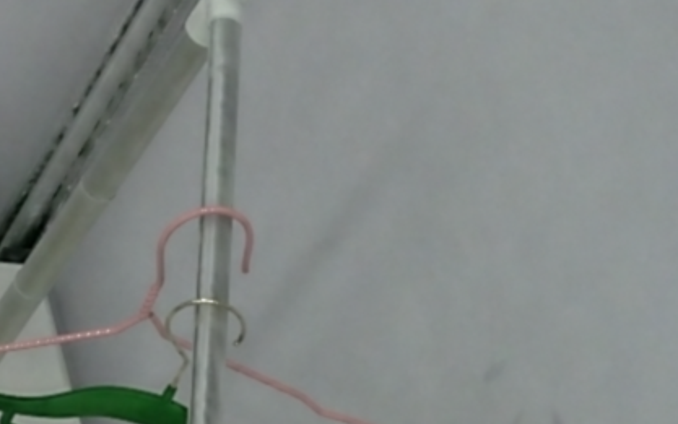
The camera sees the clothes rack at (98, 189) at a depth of 326 centimetres.
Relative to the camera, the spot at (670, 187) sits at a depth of 304 centimetres.
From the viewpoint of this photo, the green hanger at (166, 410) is 302 centimetres away.
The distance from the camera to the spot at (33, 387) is 363 centimetres.
